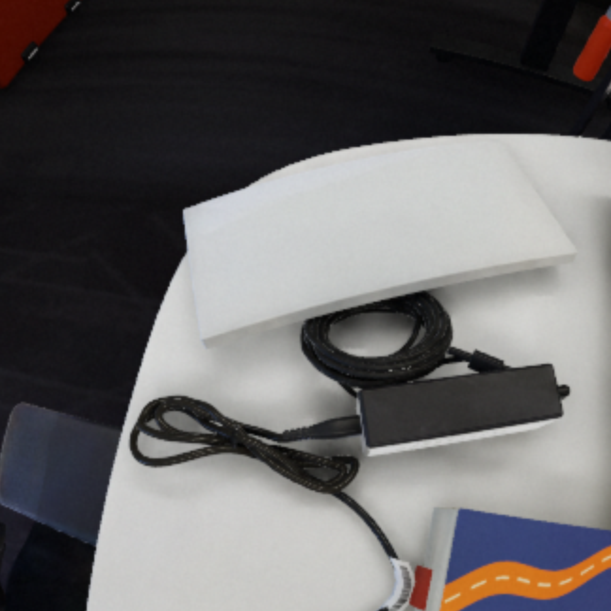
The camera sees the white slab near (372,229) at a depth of 313 mm.
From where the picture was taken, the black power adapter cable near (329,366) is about 276 mm away.
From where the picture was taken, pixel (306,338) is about 286 mm away.
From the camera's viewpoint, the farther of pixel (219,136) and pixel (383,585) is pixel (219,136).
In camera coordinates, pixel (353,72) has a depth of 1403 mm.
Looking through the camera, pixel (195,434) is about 273 mm away.
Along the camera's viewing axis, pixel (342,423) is 266 mm out.
